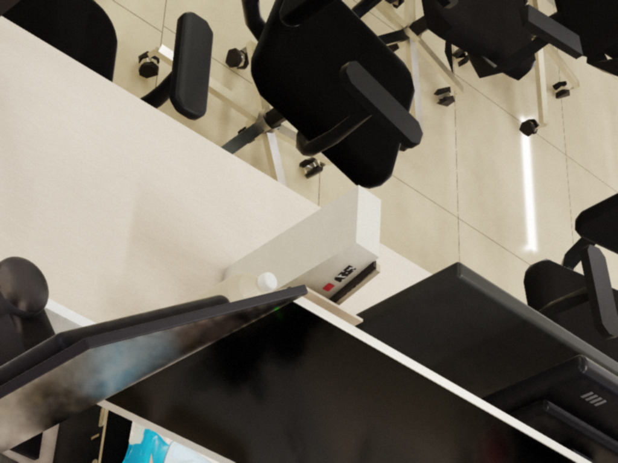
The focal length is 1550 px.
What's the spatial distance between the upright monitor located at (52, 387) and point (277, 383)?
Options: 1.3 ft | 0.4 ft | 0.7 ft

1.3 ft

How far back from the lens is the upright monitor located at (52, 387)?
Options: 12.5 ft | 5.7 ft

5.7 ft

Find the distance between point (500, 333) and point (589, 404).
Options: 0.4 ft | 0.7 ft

0.7 ft

